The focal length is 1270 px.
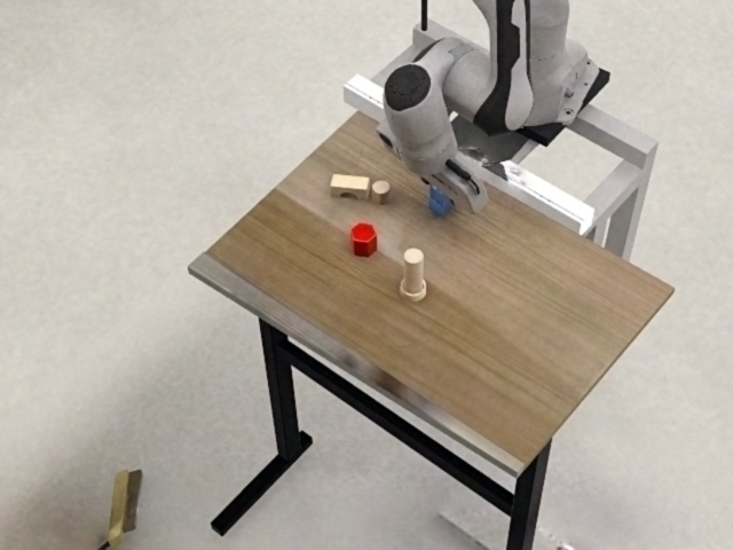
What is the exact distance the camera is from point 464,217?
206.9 centimetres

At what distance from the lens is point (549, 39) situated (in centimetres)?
204.0

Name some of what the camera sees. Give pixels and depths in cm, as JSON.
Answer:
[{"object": "tall wooden cylinder", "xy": [415, 261], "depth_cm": 189.9}, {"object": "red hexagonal block", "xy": [360, 237], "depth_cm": 199.4}, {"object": "wooden bridge block", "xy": [339, 187], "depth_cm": 207.9}]

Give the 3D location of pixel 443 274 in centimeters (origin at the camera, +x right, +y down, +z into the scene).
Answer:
(12.2, -0.1, 199.6)

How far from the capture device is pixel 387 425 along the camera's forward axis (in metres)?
2.184

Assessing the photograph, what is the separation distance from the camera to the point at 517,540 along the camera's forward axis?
211.0cm

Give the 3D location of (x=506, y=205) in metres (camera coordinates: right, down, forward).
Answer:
(0.230, -0.114, 2.082)

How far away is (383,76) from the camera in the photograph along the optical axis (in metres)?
2.346

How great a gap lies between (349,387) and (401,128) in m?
0.568

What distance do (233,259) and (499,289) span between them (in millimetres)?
426

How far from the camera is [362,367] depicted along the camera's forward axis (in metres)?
1.884

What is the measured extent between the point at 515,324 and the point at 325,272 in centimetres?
31.1

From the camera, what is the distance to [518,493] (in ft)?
6.556

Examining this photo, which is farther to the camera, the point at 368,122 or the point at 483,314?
the point at 368,122

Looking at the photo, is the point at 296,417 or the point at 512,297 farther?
the point at 296,417

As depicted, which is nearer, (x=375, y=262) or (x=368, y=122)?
(x=375, y=262)

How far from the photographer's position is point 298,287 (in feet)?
6.515

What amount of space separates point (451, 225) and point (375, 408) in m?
0.358
